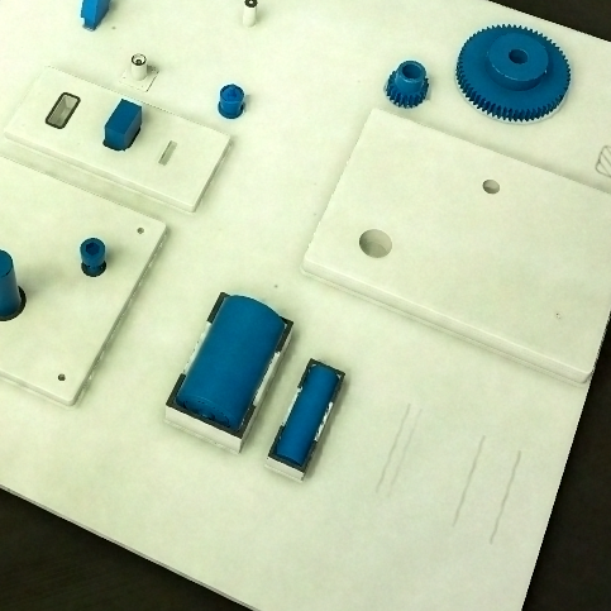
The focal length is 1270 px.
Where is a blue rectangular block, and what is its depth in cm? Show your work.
Pixel: (123, 119)
Opposite edges: (110, 145), (135, 103)
Apparent size = sqrt((135 - 110)^2 + (145 - 103)^2) = 49 px
True size ≈ 2.6 cm
Distance = focal length * true size / apparent size = 1270 * 2.6 / 49 = 67.4 cm
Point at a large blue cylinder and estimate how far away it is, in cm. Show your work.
Pixel: (247, 320)
Opposite edges: (205, 417), (259, 301)
Apparent size = sqrt((259 - 205)^2 + (417 - 301)^2) = 128 px
True size ≈ 6.1 cm
Distance = focal length * true size / apparent size = 1270 * 6.1 / 128 = 60.5 cm
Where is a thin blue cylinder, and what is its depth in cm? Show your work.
Pixel: (324, 382)
Opposite edges: (287, 460), (328, 368)
Apparent size = sqrt((328 - 287)^2 + (460 - 368)^2) = 101 px
True size ≈ 5.0 cm
Distance = focal length * true size / apparent size = 1270 * 5.0 / 101 = 62.9 cm
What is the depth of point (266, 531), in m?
0.588
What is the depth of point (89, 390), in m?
0.627
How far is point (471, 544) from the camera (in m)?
0.584
